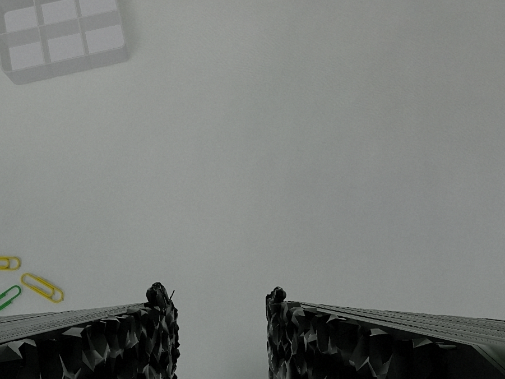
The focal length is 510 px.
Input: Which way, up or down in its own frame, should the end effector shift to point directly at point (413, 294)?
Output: down
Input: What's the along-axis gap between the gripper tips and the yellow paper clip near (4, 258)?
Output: ~192mm
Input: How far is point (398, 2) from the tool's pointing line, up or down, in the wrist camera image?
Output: up 106mm
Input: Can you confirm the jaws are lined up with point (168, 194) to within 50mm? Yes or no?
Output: yes
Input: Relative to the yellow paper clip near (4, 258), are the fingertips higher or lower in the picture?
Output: lower
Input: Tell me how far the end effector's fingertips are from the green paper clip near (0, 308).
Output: ~232mm
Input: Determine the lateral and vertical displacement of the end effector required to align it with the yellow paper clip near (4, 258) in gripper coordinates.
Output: left 126mm / down 51mm
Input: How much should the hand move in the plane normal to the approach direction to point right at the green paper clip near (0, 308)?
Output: left 125mm / down 77mm
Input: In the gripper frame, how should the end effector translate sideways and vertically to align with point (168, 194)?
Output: left 31mm / down 17mm
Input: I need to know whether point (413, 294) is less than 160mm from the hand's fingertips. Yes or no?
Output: no
